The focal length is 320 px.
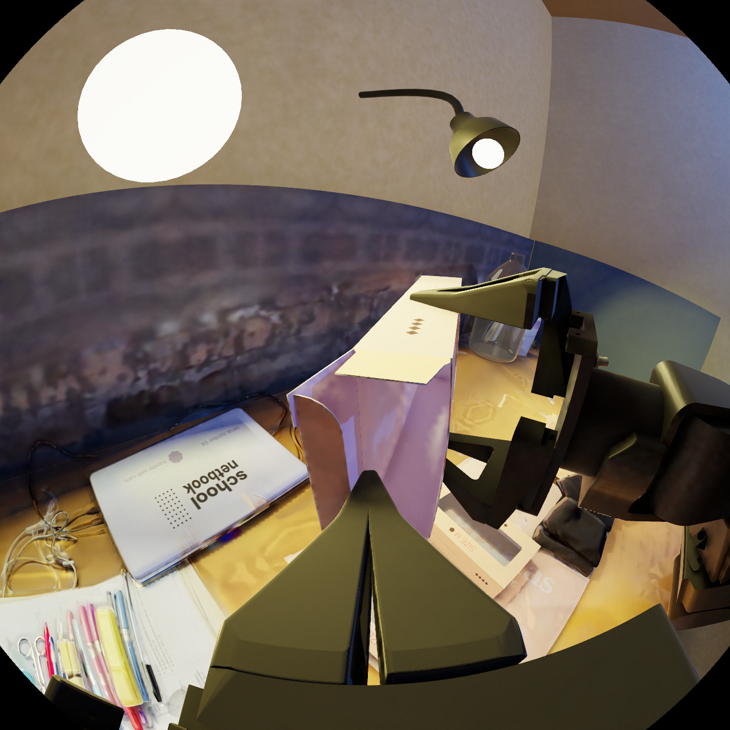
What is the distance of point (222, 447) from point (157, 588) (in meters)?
0.243

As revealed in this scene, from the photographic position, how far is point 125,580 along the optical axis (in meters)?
0.238

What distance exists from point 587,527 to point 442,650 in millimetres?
499

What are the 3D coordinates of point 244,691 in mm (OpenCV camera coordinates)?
(-15, 41, 22)

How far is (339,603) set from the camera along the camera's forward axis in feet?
0.128

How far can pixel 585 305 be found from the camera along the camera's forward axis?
1.262 m

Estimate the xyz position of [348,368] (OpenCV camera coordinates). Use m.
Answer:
(-0.005, 0.001, 0.090)

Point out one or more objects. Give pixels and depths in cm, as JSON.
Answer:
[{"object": "folded black garment", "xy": [580, 528], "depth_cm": 35.2}, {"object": "blue marker", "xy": [121, 607], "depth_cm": 20.4}, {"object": "closed laptop", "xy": [175, 507], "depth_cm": 34.0}]

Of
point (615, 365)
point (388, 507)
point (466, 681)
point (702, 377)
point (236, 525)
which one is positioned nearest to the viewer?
point (466, 681)

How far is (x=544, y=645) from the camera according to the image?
0.231 metres

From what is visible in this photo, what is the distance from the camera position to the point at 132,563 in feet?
0.835

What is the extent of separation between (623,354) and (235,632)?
5.581ft

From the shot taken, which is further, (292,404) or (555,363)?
(555,363)

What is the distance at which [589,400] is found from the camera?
0.392 feet

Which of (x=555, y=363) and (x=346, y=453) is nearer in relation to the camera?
(x=346, y=453)

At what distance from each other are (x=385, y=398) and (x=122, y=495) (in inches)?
16.55

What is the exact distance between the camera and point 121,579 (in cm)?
24.0

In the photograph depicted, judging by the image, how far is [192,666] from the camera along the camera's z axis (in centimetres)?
18.3
